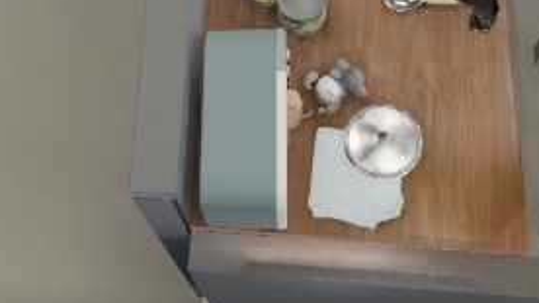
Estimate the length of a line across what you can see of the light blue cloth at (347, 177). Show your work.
Real span ≈ 10.9 cm
Endpoints: (312, 169), (400, 190)
Span in the image = √((400 − 312)² + (190 − 169)²) = 90 px
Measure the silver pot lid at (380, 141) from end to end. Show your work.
Real span ≈ 9.8 cm
Endpoints: (344, 141), (423, 141)
Span in the image = 423 − 344 = 79 px
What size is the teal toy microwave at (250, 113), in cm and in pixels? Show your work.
Real span ≈ 23.1 cm
Endpoints: (246, 228), (253, 29)
Span in the image = √((253 − 246)² + (228 − 29)²) = 199 px
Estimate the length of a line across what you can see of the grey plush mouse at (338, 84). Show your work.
Real span ≈ 6.5 cm
Endpoints: (316, 95), (362, 73)
Span in the image = √((362 − 316)² + (95 − 73)²) = 51 px
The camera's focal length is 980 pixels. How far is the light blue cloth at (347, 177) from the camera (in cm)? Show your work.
Depth = focal length × real span ÷ span in the image = 980 × 10.9 ÷ 90 = 118.7 cm
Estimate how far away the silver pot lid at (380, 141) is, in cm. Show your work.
Depth = focal length × real span ÷ span in the image = 980 × 9.8 ÷ 79 = 121.6 cm
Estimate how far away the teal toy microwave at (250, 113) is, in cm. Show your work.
Depth = focal length × real span ÷ span in the image = 980 × 23.1 ÷ 199 = 113.8 cm
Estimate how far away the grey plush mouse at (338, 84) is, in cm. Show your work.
Depth = focal length × real span ÷ span in the image = 980 × 6.5 ÷ 51 = 124.9 cm
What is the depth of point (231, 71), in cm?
112.9
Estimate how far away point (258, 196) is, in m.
1.08
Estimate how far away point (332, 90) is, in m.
1.24
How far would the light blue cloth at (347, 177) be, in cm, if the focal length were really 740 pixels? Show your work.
Depth = focal length × real span ÷ span in the image = 740 × 10.9 ÷ 90 = 89.6 cm
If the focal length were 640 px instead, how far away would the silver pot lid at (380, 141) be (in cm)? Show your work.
Depth = focal length × real span ÷ span in the image = 640 × 9.8 ÷ 79 = 79.4 cm
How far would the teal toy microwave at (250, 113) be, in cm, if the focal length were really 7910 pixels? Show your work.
Depth = focal length × real span ÷ span in the image = 7910 × 23.1 ÷ 199 = 918.2 cm
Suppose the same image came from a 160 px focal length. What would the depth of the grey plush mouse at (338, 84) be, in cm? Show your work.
Depth = focal length × real span ÷ span in the image = 160 × 6.5 ÷ 51 = 20.4 cm
